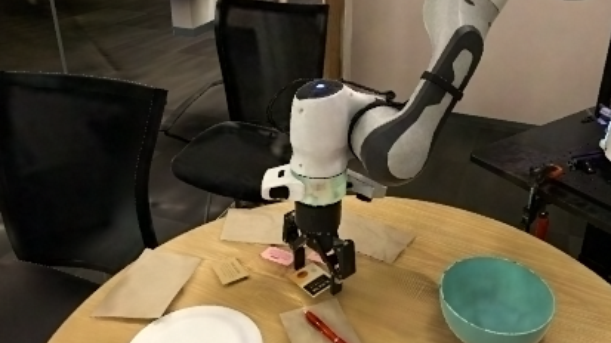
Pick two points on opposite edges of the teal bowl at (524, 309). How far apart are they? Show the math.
Actual size ≈ 17.2 cm
Edge pixels: (440, 305), (555, 305)
Size in pixels = 555 − 440 = 115 px
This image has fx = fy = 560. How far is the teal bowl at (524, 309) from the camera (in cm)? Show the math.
Depth = focal length × actual size ÷ size in pixels = 560 × 17.2 ÷ 115 = 83.8 cm
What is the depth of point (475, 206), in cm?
256.3
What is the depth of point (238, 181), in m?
1.756
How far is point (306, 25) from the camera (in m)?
2.066
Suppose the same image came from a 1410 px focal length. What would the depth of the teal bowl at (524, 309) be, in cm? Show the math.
Depth = focal length × actual size ÷ size in pixels = 1410 × 17.2 ÷ 115 = 210.9 cm
